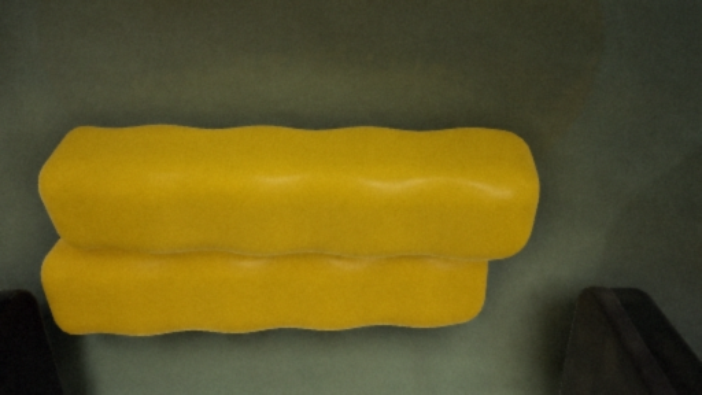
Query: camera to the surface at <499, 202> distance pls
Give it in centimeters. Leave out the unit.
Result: 5.6
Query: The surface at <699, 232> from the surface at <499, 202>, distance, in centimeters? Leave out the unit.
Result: 2.2
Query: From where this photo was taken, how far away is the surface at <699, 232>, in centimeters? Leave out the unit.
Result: 6.1
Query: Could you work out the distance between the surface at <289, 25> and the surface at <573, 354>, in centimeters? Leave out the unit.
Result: 4.8
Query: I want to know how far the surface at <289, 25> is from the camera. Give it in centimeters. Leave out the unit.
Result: 6.0
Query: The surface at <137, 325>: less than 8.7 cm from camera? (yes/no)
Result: Yes
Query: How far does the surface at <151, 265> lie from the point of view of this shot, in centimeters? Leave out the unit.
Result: 6.5
